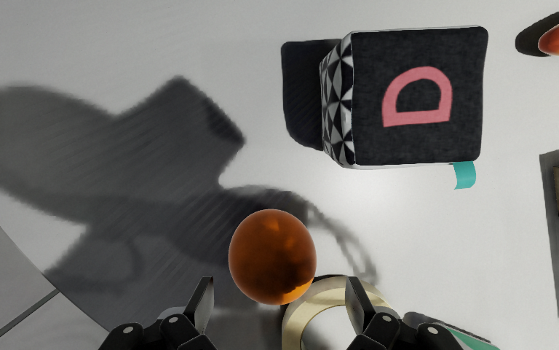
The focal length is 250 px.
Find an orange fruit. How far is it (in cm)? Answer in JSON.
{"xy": [260, 247], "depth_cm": 16.9}
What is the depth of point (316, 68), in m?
0.209
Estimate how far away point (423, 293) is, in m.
0.247
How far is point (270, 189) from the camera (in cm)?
22.6
